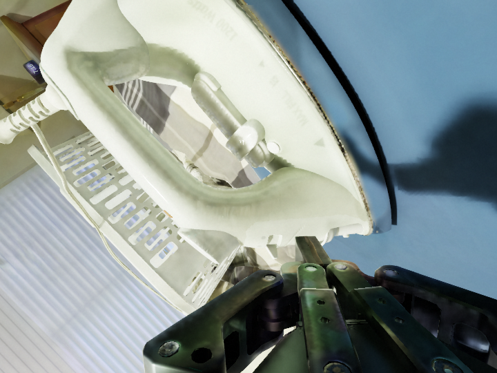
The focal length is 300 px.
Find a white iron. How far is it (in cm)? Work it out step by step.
Position in the image: (313, 144)
Edge pixels: (145, 191), (319, 37)
Size in the image = √((319 − 145)² + (191 − 37)²) = 232 px
Real size ≈ 13.6 cm
Distance = focal length × real size / size in the image = 300 × 13.6 / 232 = 17.6 cm
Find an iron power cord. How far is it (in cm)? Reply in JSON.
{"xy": [50, 99], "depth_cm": 17.0}
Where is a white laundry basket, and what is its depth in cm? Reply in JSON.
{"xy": [150, 264], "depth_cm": 59.2}
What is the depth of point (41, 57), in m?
0.160
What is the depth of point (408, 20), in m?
0.130
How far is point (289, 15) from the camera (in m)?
0.163
